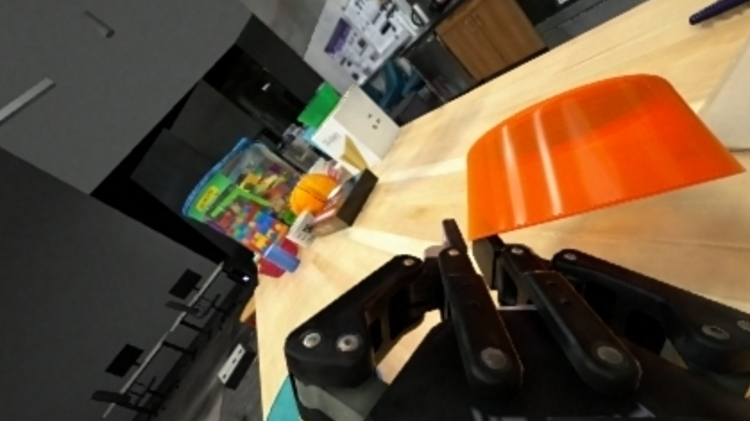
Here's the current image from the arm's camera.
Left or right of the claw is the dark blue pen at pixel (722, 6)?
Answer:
right
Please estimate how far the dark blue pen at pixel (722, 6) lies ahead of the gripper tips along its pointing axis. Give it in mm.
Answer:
102
